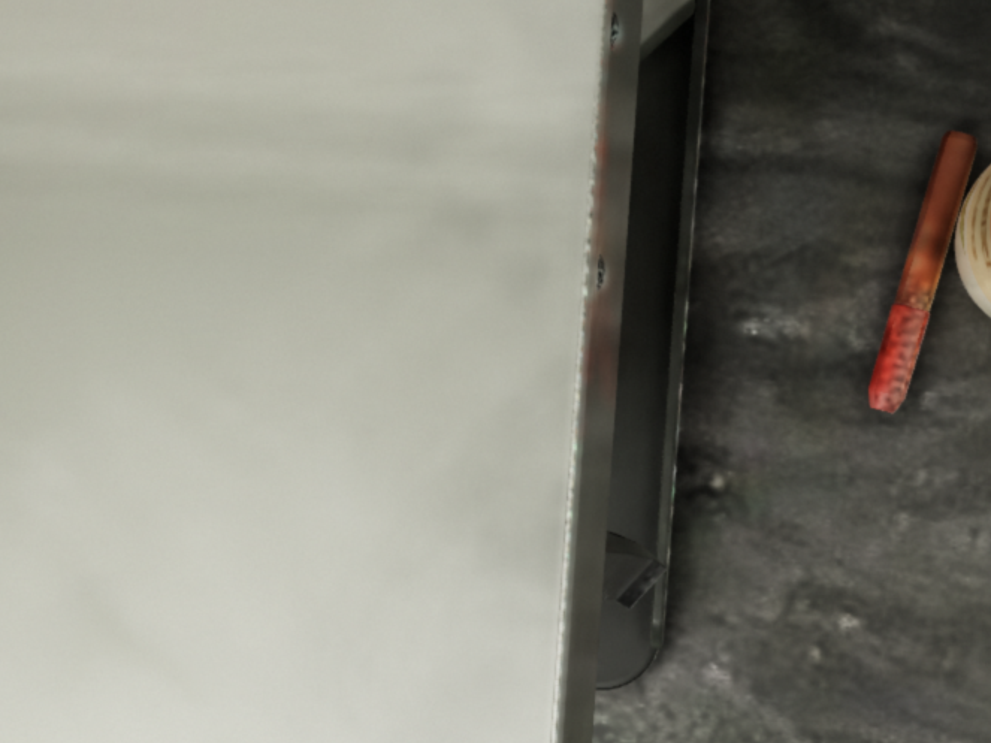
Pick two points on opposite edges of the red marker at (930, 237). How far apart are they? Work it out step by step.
Physical size ≈ 11.0 cm
Edges: (882, 410), (961, 131)
Size in pixels = √((961 - 882)² + (410 - 131)²) = 290 px
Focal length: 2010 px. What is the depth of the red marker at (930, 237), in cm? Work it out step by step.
Depth = focal length · physical size / size in pixels = 2010 · 11.0 / 290 = 76.2 cm
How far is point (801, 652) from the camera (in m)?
0.80
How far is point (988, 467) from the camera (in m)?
0.79
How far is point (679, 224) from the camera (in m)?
0.78
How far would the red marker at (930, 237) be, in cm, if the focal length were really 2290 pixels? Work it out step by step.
Depth = focal length · physical size / size in pixels = 2290 · 11.0 / 290 = 86.9 cm
